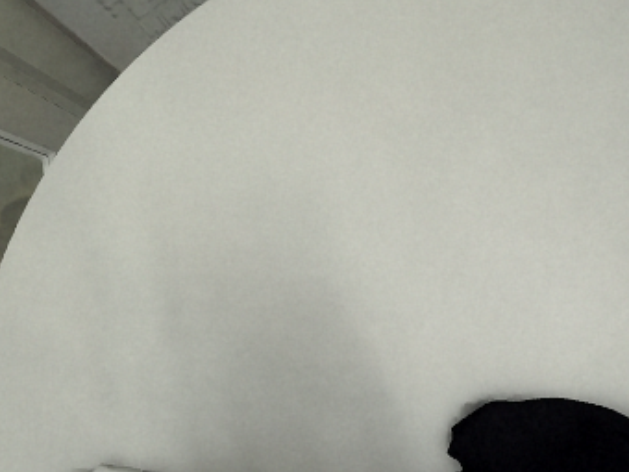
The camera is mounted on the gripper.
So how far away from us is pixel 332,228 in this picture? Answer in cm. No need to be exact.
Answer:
27
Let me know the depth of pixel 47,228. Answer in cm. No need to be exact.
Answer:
37
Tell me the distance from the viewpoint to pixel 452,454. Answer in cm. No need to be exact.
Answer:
22
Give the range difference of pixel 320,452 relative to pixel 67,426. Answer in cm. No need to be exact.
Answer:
-7
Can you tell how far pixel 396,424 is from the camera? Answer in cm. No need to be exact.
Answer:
23
